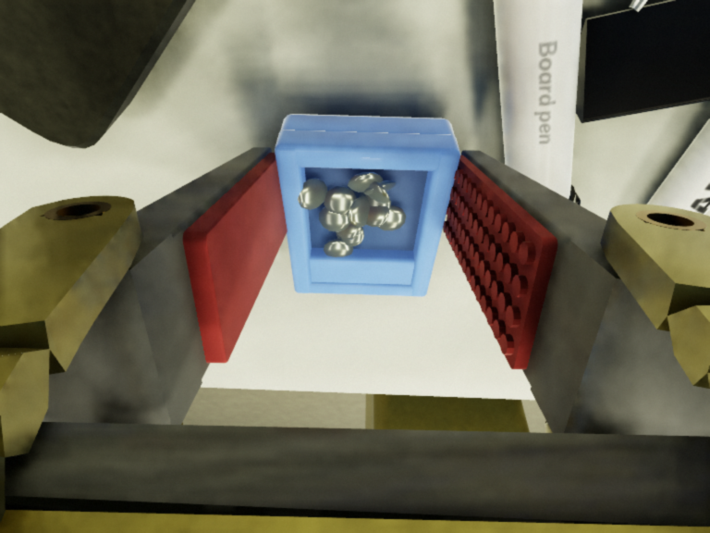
<question>Let me know whether point <330, 102> is farther from the camera than 5 centimetres. True or false?</question>
<answer>True.</answer>
<question>quick q: point <582, 142> under 8 centimetres from the cam? True or false?</question>
<answer>False.</answer>
<question>Which of these is closer to the viewer: point <359, 488> or point <483, 68>?</question>
<answer>Point <359, 488>.</answer>
